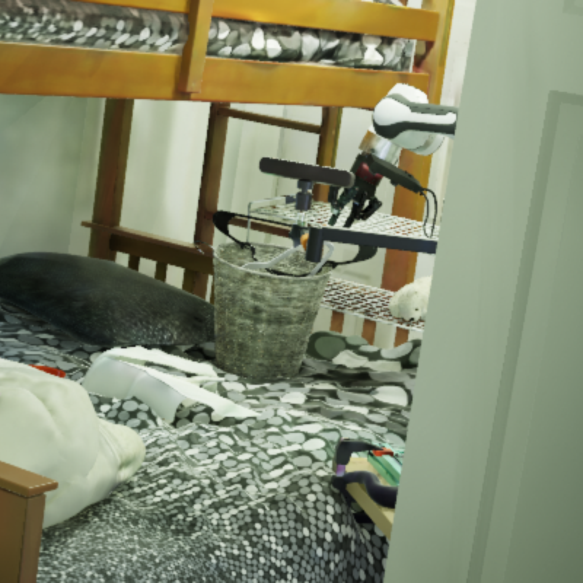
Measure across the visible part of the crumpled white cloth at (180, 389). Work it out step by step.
Actual size ≈ 34.7 cm
Edges: (93, 364), (257, 412)
Apparent size = √((257 - 93)² + (412 - 364)²) = 171 px
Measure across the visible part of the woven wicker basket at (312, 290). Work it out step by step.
Actual size ≈ 23.3 cm
Edges: (214, 303), (311, 328)
Apparent size = √((311 - 214)² + (328 - 303)²) = 100 px
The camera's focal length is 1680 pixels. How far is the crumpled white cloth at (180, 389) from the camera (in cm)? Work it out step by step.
Distance = focal length × actual size / apparent size = 1680 × 34.7 / 171 = 340.9 cm
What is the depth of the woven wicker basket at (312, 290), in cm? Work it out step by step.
Distance = focal length × actual size / apparent size = 1680 × 23.3 / 100 = 391.4 cm
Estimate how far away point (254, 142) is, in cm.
550.2
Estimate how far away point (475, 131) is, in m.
2.014
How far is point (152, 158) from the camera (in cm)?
514.7
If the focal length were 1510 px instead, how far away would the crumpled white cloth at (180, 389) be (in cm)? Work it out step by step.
Distance = focal length × actual size / apparent size = 1510 × 34.7 / 171 = 306.4 cm
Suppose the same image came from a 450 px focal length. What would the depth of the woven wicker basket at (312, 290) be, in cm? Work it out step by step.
Distance = focal length × actual size / apparent size = 450 × 23.3 / 100 = 104.8 cm
